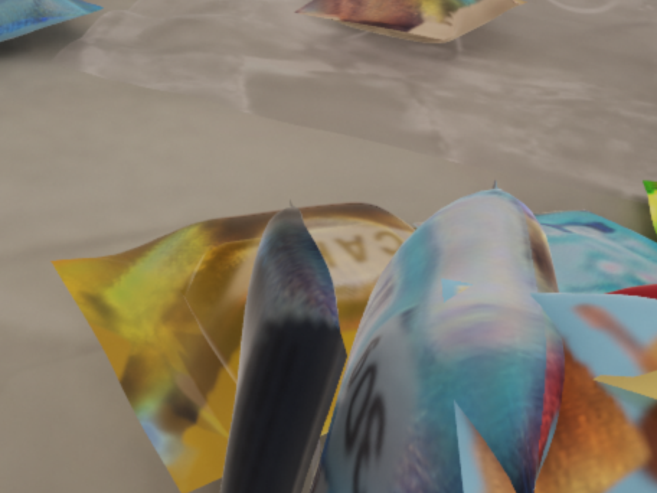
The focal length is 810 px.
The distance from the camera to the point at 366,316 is six inches.
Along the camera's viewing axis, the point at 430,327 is four inches out.
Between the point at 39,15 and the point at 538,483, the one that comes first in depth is the point at 538,483.
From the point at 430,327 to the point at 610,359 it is one inch.
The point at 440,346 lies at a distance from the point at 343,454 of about one inch.
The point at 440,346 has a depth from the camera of four inches.
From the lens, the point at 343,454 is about four inches away.
